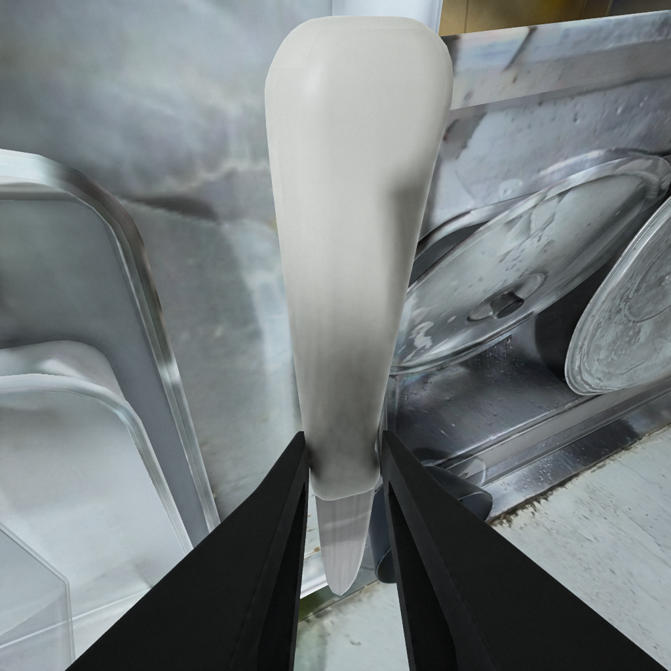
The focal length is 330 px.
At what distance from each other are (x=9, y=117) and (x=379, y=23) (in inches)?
4.07

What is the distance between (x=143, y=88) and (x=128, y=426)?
0.098 meters

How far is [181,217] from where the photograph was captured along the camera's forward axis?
0.115 metres

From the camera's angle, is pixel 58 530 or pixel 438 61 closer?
pixel 438 61

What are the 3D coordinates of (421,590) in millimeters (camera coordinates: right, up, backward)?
(21, -61, -81)

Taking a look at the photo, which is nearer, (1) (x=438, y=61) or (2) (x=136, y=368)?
(1) (x=438, y=61)

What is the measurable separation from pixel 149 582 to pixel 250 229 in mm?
268

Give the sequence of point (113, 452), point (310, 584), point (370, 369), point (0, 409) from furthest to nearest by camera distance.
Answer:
point (310, 584) → point (113, 452) → point (0, 409) → point (370, 369)

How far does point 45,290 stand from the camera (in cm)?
11.0

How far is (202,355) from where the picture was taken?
152mm

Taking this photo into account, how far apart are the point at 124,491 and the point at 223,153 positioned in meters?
0.173

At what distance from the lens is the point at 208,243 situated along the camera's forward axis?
0.124 m

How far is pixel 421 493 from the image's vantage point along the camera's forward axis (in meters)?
0.069

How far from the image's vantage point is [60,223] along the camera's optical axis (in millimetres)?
101

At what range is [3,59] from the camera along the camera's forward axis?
81 mm

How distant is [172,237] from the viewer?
11.8cm

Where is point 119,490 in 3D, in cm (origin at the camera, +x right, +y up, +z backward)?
(-11.2, -8.0, -17.4)
